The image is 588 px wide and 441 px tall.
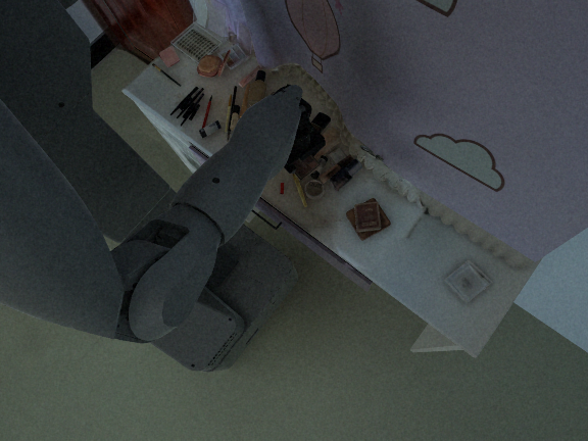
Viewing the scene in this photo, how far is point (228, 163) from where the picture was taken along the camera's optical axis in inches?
21.76

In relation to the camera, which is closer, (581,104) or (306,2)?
(581,104)

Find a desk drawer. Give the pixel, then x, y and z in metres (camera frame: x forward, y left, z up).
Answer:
(345,264), at (0.909, -0.125, -0.108)

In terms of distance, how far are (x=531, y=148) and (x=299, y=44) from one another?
619mm

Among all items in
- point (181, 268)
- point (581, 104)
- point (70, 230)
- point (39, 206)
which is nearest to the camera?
point (39, 206)

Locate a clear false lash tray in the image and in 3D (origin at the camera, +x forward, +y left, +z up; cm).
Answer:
(207, 16), at (115.3, 26.4, 62.4)

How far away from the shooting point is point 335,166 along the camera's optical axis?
96.2 centimetres

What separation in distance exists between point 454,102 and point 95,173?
60.7cm

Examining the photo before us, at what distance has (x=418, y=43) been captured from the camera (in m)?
0.604

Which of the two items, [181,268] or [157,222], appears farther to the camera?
[157,222]

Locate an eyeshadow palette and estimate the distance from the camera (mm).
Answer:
[368, 215], 901 mm

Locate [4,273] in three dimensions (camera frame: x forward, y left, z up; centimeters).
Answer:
(28.4, 21.7, -4.0)

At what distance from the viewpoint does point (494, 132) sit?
0.626m

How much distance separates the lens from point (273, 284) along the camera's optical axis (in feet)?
4.540

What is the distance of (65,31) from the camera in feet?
1.483

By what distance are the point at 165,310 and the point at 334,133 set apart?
2.354 ft

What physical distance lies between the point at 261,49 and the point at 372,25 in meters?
0.449

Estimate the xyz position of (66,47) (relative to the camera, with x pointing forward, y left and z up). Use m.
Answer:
(0.463, 0.279, 0.212)

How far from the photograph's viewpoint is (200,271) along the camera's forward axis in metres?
0.477

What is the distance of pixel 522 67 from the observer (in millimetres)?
521

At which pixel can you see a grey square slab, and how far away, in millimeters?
(464,284), 832 millimeters

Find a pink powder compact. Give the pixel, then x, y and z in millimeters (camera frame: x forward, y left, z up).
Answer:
[216,70], at (1121, 229, 446)
